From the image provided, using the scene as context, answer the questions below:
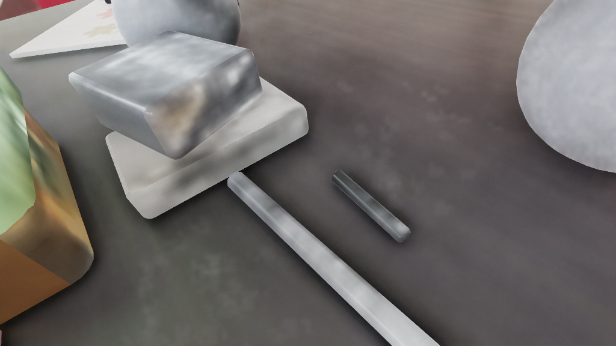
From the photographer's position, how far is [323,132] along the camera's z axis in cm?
11.5

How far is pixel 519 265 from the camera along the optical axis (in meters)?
0.07

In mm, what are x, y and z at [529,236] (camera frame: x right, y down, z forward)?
(56, 16, 75)

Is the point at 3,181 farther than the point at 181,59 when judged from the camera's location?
No

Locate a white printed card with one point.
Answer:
(82,29)

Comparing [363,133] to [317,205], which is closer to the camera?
[317,205]

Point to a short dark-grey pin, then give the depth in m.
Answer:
(343, 184), 0.090 m

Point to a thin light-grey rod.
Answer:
[297, 237]

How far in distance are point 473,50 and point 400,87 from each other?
0.05 metres

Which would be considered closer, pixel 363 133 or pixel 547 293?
pixel 547 293

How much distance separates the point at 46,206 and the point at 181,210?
0.03 metres

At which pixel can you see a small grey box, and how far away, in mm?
(195,80), 89 mm

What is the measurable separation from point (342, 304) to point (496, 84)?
0.11 meters

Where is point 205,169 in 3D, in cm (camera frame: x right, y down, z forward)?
(-3.2, -0.1, 9.4)

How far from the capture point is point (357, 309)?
0.07m

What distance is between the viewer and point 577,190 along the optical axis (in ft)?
0.27

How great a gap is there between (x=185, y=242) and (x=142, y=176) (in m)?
0.02

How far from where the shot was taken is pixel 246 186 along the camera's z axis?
0.298ft

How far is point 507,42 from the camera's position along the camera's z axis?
149mm

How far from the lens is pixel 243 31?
0.666 ft

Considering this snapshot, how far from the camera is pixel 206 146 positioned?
3.81 inches
